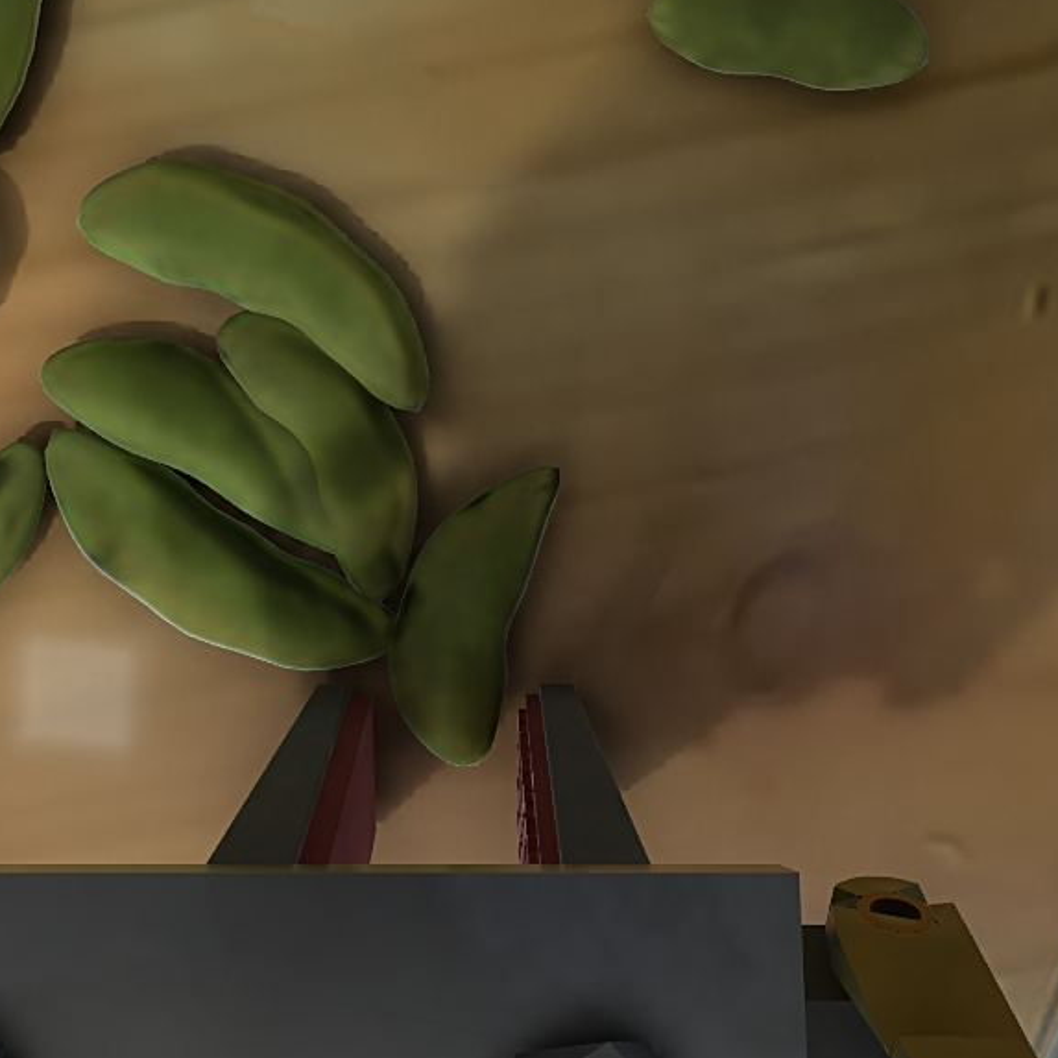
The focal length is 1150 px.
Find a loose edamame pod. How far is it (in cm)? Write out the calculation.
Location: (172, 237)
Endpoints: (111, 177), (420, 341)
Span in the image = sqrt((420 - 111)**2 + (341 - 177)**2) = 350 px
Physical span ~ 4.1 cm
Depth = focal length * physical span / span in the image = 1150 * 4.1 / 350 = 13.5 cm
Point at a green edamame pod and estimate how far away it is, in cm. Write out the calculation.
Location: (436, 693)
Endpoints: (427, 747), (495, 485)
Span in the image = sqrt((495 - 427)**2 + (747 - 485)**2) = 271 px
Physical span ~ 3.7 cm
Depth = focal length * physical span / span in the image = 1150 * 3.7 / 271 = 15.7 cm
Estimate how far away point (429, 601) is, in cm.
14.8
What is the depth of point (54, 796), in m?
0.163
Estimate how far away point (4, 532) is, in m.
0.145
